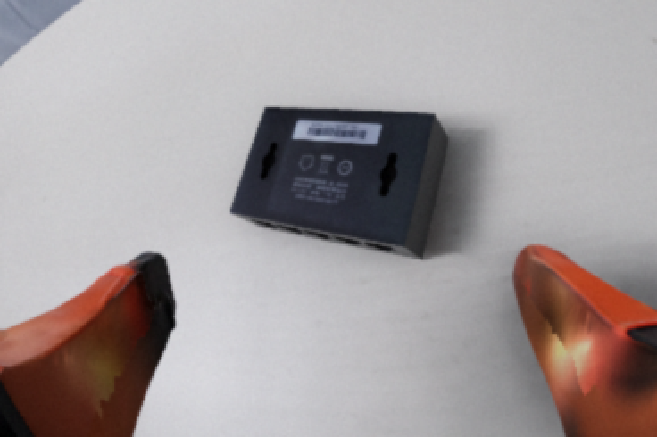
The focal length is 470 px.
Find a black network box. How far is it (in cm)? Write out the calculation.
Location: (354, 152)
Opposite edges: (326, 240), (352, 109)
Span in the image = √((352 − 326)² + (240 − 109)²) = 134 px
Real span ≈ 5.6 cm
Depth = focal length × real span / span in the image = 470 × 5.6 / 134 = 19.6 cm
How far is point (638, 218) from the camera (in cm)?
14.4
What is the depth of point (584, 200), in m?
0.156
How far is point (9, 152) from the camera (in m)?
0.406
